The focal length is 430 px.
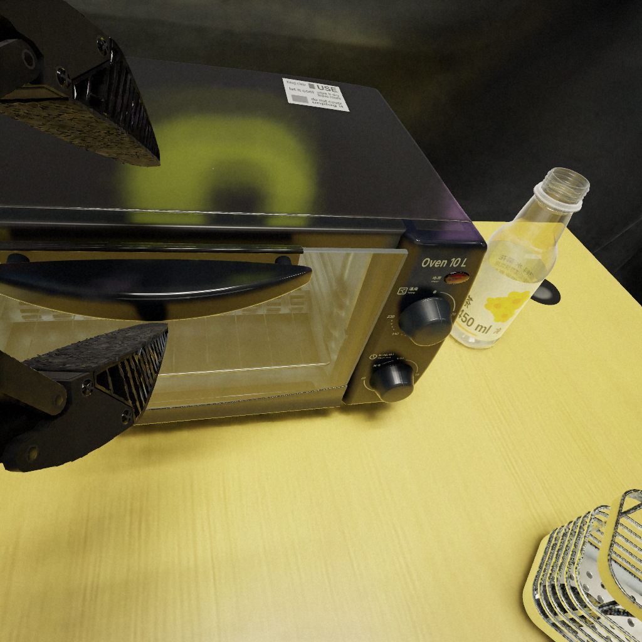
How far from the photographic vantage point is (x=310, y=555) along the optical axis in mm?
312

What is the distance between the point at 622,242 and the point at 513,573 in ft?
3.119

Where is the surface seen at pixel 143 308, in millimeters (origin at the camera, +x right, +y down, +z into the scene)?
(-76, -6, 186)

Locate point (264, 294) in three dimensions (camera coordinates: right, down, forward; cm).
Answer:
(-2.7, -1.3, 20.7)

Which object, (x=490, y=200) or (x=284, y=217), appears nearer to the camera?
(x=284, y=217)

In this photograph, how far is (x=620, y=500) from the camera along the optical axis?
271mm

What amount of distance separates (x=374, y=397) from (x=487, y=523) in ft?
0.443

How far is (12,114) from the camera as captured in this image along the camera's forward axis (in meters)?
0.125

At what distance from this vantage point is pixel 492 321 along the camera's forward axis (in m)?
0.443

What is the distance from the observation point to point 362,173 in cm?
28.2

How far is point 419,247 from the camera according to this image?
24.6cm

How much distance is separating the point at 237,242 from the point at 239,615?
0.239 meters

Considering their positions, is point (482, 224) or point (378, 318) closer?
point (378, 318)

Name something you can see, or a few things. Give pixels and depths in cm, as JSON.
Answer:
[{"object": "clear container", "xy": [509, 281], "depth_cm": 40.5}, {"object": "silver wire utensil basket", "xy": [555, 560], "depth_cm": 29.8}]

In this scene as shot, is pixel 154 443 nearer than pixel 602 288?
Yes

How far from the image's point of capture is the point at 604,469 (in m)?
0.408

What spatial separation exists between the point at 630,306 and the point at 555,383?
22.5cm

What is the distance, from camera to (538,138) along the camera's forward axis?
74.7 cm
